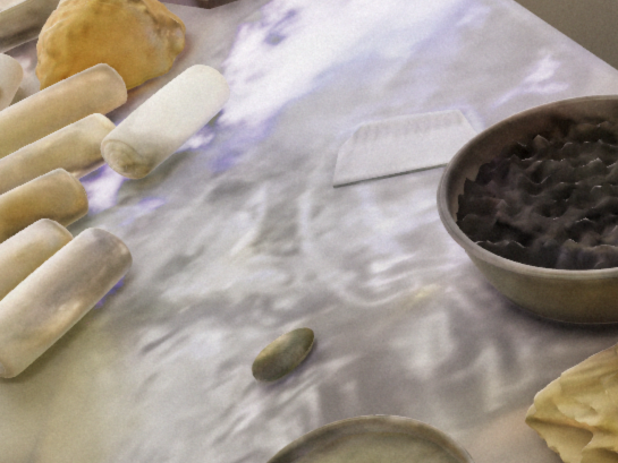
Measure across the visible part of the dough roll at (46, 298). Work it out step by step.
Physical size ≈ 6.1 cm
Edges: (27, 277), (72, 326)
Size in pixels = √((72 - 27)² + (326 - 277)²) = 67 px
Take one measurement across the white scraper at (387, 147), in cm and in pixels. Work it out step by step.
Physical size ≈ 14.9 cm
Edges: (338, 157), (474, 130)
Size in pixels = √((474 - 338)² + (157 - 130)²) = 139 px
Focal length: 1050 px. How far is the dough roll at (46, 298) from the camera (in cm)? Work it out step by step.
Depth = focal length × physical size / size in pixels = 1050 × 6.1 / 67 = 95.6 cm
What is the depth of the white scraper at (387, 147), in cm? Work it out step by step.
Depth = focal length × physical size / size in pixels = 1050 × 14.9 / 139 = 112.6 cm
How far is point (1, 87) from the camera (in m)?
1.35
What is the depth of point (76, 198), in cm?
109.8
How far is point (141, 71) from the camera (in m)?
1.36
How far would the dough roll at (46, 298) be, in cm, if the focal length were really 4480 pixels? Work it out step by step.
Depth = focal length × physical size / size in pixels = 4480 × 6.1 / 67 = 407.9 cm
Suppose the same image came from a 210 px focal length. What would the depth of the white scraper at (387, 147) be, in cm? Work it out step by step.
Depth = focal length × physical size / size in pixels = 210 × 14.9 / 139 = 22.5 cm
